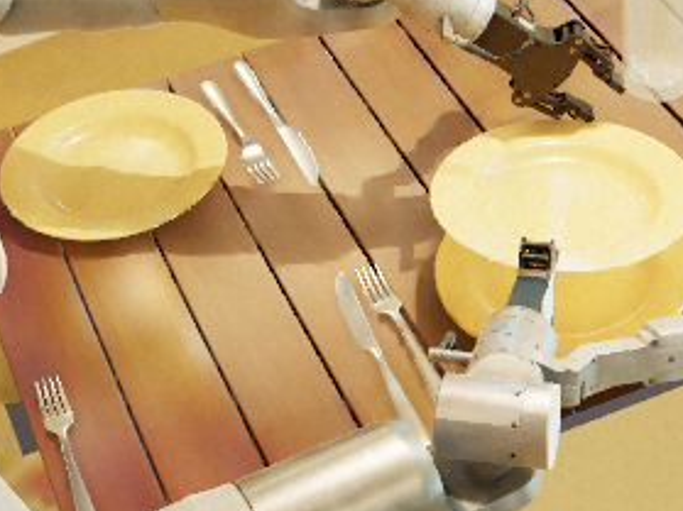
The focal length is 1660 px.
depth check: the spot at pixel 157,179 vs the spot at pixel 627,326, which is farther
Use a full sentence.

Of the spot at pixel 157,179 and the spot at pixel 627,326, the more remote from the camera is the spot at pixel 157,179.

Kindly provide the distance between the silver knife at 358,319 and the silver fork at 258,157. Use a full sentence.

The Euclidean distance from the silver knife at 358,319 to the silver fork at 258,157 measures 25 cm.

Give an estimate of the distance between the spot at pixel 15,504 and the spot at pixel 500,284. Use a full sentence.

The segment joining the spot at pixel 15,504 and the spot at pixel 500,284 has a length of 58 cm.

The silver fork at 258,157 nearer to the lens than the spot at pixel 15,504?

Nope.

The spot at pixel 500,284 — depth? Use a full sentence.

The camera is separated from the spot at pixel 500,284 by 147 cm.

